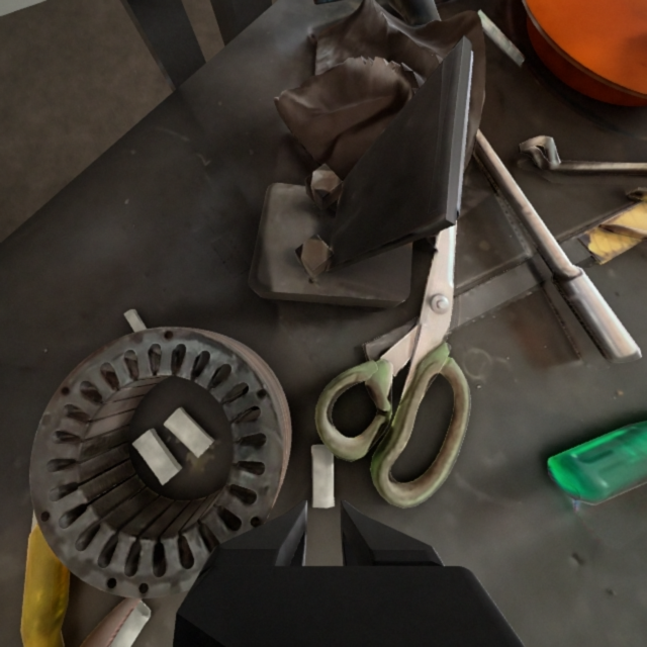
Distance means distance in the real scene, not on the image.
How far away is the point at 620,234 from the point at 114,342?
0.33m

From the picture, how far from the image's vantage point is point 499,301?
0.502ft

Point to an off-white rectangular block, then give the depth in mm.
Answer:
[324, 459], 136 mm

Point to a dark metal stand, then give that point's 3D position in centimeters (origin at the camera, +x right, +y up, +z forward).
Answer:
[372,239], at (1.9, 3.3, 8.9)

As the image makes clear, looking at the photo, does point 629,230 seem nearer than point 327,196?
No

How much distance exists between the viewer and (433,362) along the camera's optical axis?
138mm

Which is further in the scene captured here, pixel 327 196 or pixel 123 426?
pixel 123 426

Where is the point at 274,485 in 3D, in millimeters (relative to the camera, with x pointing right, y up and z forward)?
(-25, -81, 113)

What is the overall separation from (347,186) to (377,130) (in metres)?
0.06

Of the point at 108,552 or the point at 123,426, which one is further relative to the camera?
the point at 123,426

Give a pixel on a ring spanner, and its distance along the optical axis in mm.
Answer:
[615,168], 164 mm

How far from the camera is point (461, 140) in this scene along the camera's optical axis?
6.6 centimetres

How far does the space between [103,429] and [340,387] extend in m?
0.14

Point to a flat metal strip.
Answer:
(528, 273)

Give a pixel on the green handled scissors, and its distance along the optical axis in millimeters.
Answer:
(435, 311), 147 millimeters

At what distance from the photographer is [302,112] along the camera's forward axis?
0.15m

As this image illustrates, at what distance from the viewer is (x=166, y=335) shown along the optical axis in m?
0.12

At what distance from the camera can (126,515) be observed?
0.12 meters

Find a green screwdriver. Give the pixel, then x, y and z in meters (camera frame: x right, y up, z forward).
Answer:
(623, 464), at (0.159, -0.075, 0.120)

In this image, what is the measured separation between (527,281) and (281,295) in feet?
0.55

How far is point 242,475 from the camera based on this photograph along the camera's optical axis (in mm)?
114

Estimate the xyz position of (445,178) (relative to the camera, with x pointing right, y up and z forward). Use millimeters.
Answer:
(34, 41, 63)

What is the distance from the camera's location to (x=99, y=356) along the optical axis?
122 millimetres
